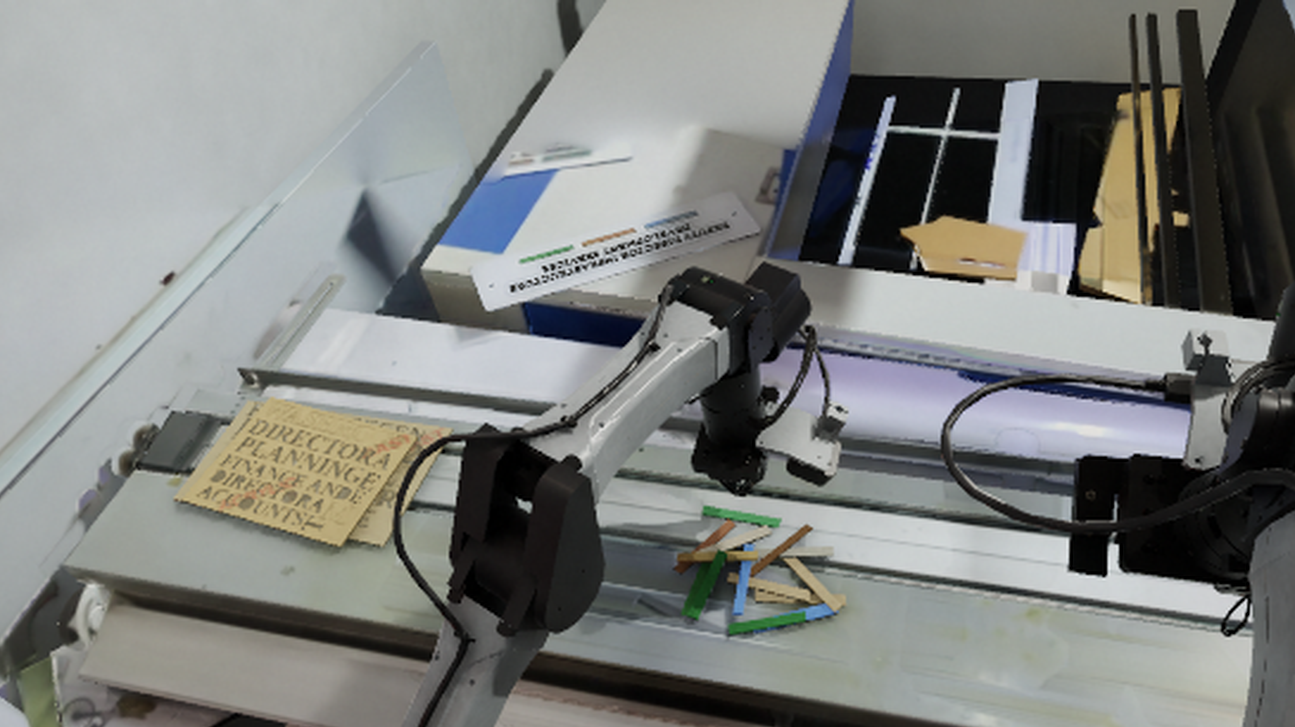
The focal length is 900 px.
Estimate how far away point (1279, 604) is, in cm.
31.1
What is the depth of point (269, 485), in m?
1.03
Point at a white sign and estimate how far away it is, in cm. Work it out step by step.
Position in the image: (673, 236)
Edges: (478, 290), (747, 211)
Apparent size = √((747 - 478)² + (290 - 211)²) = 280 px
True size ≈ 42.8 cm
Distance from the camera = focal length · true size / apparent size = 900 · 42.8 / 280 = 137.6 cm
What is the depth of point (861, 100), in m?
2.12
